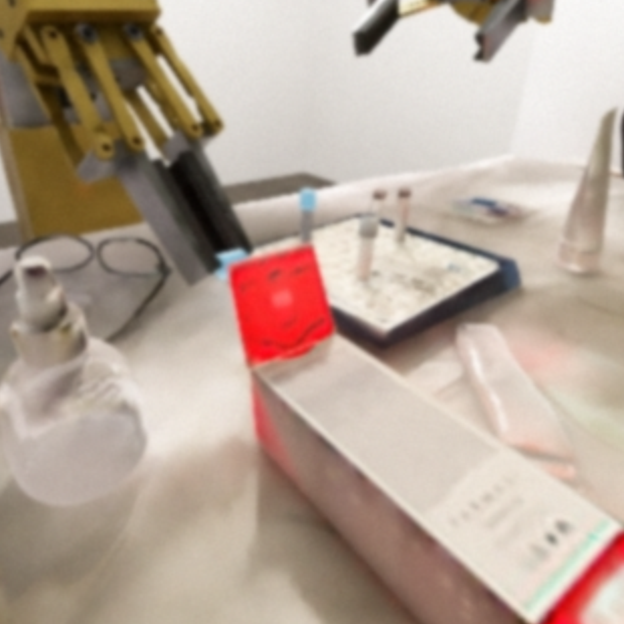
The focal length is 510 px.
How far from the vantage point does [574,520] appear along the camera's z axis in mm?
179

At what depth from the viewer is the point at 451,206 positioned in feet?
2.138

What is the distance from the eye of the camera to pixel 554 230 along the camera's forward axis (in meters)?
0.593

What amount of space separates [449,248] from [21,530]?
39.3 centimetres

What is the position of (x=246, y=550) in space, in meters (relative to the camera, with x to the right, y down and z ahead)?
(-0.029, 0.103, 0.219)

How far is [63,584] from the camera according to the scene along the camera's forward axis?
202 mm

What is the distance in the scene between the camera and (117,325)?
1.240 feet

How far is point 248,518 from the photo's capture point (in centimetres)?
23.3

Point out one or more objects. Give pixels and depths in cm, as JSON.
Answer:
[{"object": "plastic wrapper", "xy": [492, 371], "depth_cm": 32.9}, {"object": "clear bottle", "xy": [79, 417], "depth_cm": 21.3}, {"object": "dark blue tray", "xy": [468, 300], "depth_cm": 41.1}]

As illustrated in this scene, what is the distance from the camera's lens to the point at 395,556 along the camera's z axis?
192 millimetres

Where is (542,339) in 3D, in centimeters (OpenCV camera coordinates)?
(17.0, 2.0, 38.2)

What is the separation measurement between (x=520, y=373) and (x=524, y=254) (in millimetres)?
235

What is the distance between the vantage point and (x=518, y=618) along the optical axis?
0.488 ft
